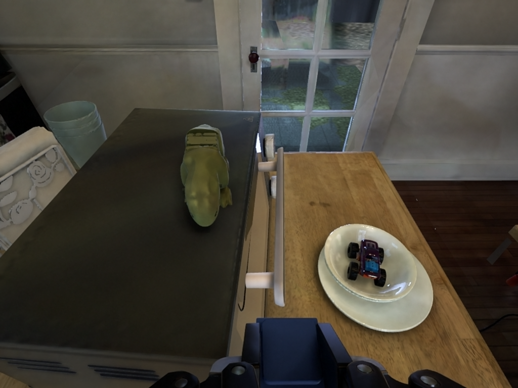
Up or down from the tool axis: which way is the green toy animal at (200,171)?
In the end effector's frame, pointing straight at the green toy animal at (200,171) requires the gripper to move up.
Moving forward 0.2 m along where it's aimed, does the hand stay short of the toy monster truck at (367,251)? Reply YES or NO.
YES
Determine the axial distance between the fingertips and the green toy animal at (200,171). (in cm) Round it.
The fingertips would come level with the green toy animal at (200,171) after a forward move of 9 cm.
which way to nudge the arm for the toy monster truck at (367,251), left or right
To center on the toy monster truck at (367,251), the arm must translate right.
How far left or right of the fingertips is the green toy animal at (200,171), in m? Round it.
The TCP must translate sideways to align with the green toy animal at (200,171), by 0.07 m left.
